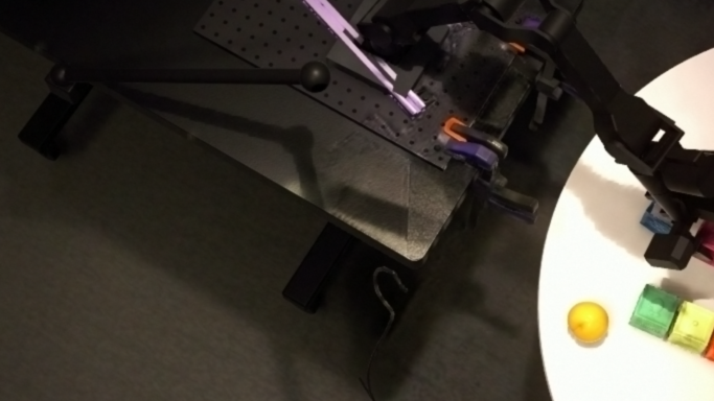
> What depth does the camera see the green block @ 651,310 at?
192 cm
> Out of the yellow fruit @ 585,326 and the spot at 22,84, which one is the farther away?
the spot at 22,84
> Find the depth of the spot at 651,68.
294 cm
